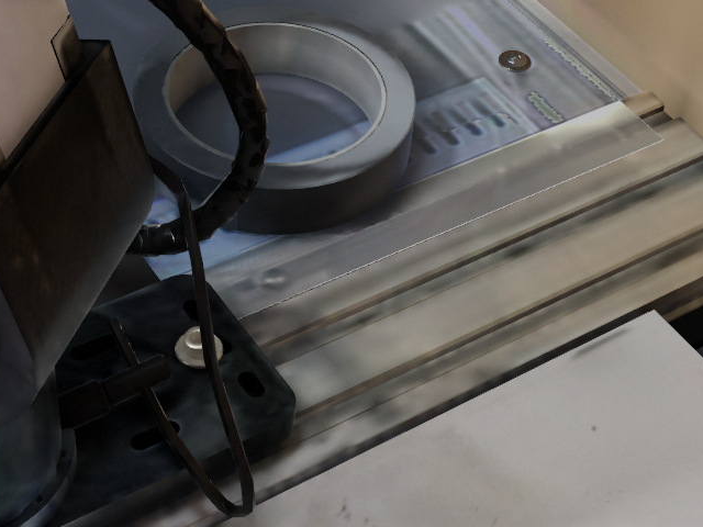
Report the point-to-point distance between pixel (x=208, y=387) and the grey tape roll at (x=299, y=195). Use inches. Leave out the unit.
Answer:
3
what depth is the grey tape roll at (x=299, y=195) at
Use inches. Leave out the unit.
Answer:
20
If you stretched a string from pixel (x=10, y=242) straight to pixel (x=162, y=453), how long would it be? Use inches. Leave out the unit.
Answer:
6
